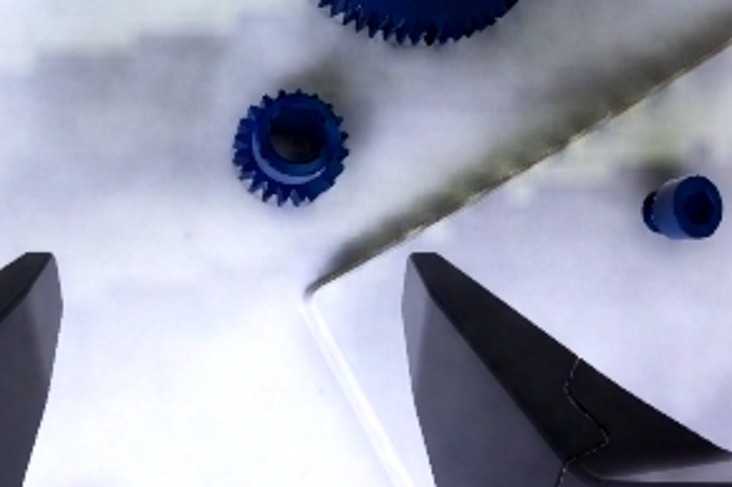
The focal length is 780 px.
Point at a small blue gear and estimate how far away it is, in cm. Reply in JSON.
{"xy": [316, 127], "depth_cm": 15.0}
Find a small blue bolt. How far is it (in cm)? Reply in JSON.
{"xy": [677, 200], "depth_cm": 13.6}
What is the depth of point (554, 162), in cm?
15.1
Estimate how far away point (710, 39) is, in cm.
17.2
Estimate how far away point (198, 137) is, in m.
0.162
